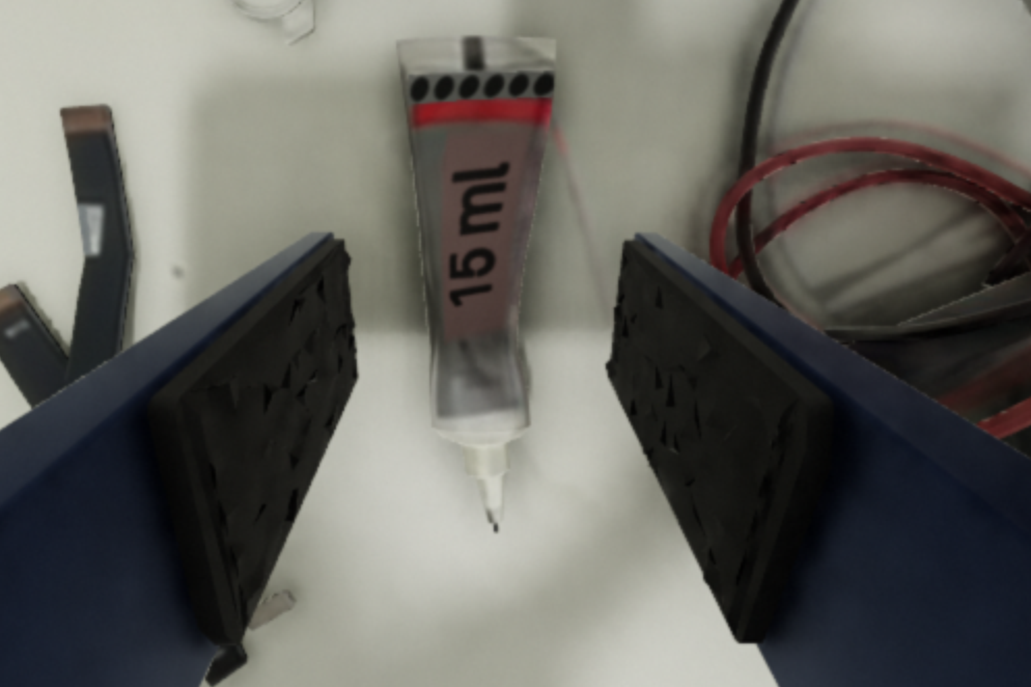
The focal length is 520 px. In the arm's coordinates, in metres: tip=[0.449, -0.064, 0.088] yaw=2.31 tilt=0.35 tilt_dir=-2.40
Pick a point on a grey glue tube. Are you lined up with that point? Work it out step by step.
Grey glue tube: at (461, 167)
Going straight down, the gripper lands at: (482, 310)
Error right in the picture ≈ -0.004 m
Error up in the picture ≈ 0.030 m
Picture right, in the arm's axes = (cos(yaw), sin(yaw)) = (cos(2.31), sin(2.31)) = (-0.674, 0.739)
Picture up, in the arm's axes = (-sin(yaw), cos(yaw)) = (-0.739, -0.674)
Move = error right × picture right + error up × picture up = -0.004 × (-0.674, 0.739) + 0.030 × (-0.739, -0.674) = (-0.019, -0.023) m
Goal = tip + move = (0.449, -0.064) + (-0.019, -0.023) = (0.430, -0.087) m
Distance to move = √((-0.019)² + (-0.023)²) = 0.030 m
Lined up (within 0.02 m)? 0.030 ≥ 0.02, so no
